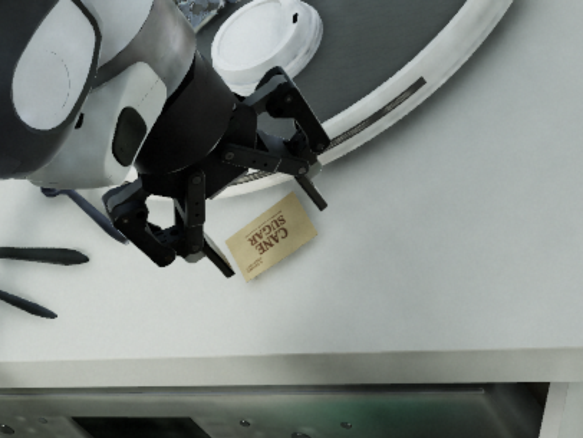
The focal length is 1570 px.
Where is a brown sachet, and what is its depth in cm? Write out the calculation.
Location: (270, 227)
Edges: (235, 262), (305, 212)
Size in the image = √((305 − 235)² + (262 − 212)²) = 86 px
Physical size ≈ 6.0 cm
Distance = focal length × physical size / size in the image = 1570 × 6.0 / 86 = 109.5 cm
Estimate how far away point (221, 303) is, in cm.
108.6
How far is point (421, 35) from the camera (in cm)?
110.9
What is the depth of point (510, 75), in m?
1.07
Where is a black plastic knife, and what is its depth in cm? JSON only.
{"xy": [66, 253], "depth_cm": 119.5}
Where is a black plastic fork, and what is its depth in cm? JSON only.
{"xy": [5, 296], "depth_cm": 119.6}
